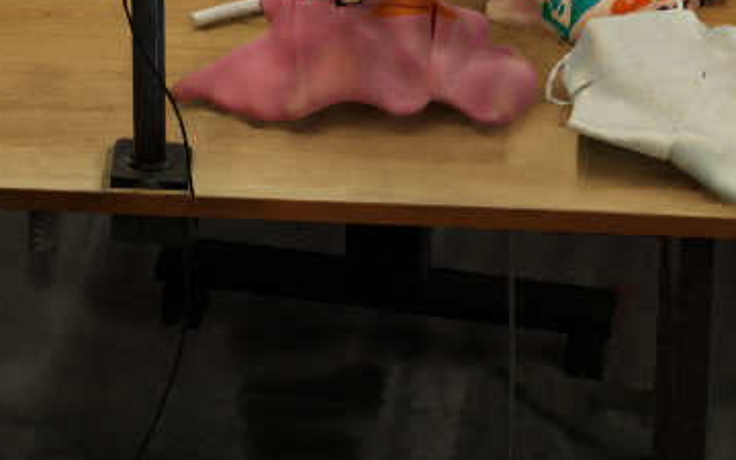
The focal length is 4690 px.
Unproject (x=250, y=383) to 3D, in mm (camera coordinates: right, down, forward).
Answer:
(-135, 176, 5381)

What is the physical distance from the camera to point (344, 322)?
18.033ft

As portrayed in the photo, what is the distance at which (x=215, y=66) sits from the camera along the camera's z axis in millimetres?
4179

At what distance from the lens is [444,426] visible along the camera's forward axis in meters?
5.32

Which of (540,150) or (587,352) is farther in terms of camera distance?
(587,352)

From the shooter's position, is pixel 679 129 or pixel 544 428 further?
pixel 544 428

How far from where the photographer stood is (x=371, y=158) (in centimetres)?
411.2

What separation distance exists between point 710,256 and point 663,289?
578 millimetres

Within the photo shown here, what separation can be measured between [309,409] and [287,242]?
14.30 inches

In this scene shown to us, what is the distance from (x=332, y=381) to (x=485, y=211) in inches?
53.64

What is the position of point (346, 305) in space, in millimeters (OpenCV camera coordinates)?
(-25, 89, 5527)

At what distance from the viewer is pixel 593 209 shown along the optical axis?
4.05 metres

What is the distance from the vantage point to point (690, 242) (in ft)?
13.47

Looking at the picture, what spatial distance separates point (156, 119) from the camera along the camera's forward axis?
404.8 cm

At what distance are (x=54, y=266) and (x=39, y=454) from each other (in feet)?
1.42

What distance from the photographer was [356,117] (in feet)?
13.69

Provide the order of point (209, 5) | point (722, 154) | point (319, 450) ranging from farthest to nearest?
point (319, 450)
point (209, 5)
point (722, 154)
